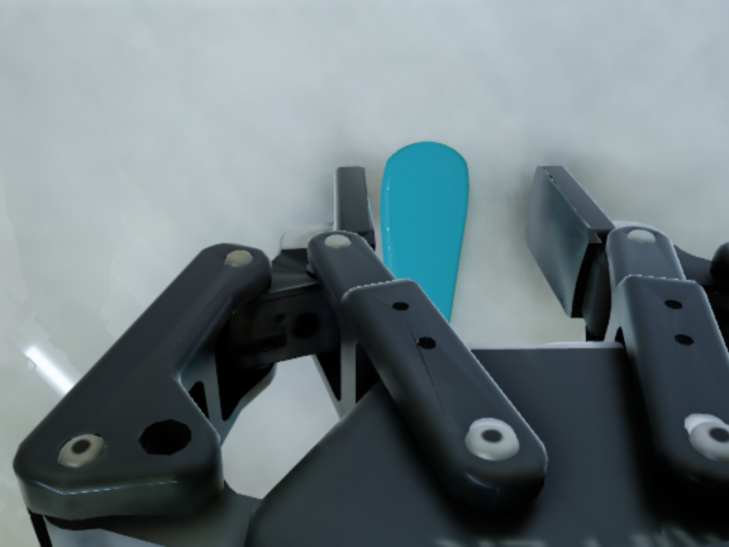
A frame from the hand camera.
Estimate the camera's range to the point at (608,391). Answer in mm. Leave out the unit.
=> 93
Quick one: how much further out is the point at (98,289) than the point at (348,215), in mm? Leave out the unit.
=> 39
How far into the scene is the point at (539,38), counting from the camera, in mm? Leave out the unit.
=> 174
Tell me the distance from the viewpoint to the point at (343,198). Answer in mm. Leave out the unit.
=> 145
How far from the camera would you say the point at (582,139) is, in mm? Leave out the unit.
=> 180
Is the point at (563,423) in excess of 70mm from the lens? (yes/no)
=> Yes
